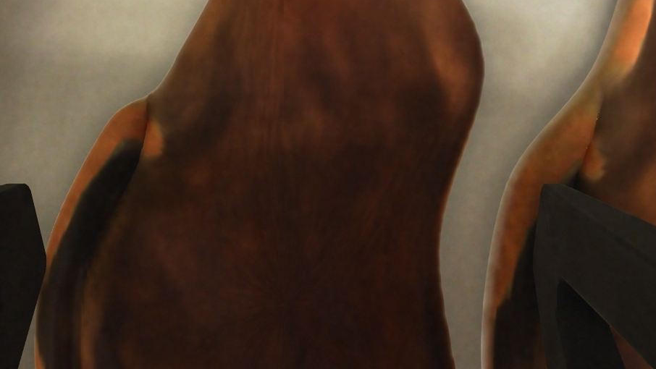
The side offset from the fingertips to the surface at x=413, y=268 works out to 1.8 cm to the right.
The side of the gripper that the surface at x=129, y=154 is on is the left.
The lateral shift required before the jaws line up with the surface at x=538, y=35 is 4.2 cm to the right.
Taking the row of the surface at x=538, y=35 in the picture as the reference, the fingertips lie below it.
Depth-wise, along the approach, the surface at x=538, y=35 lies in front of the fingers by 4.4 cm.
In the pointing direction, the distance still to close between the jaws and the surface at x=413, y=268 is 0.7 cm.
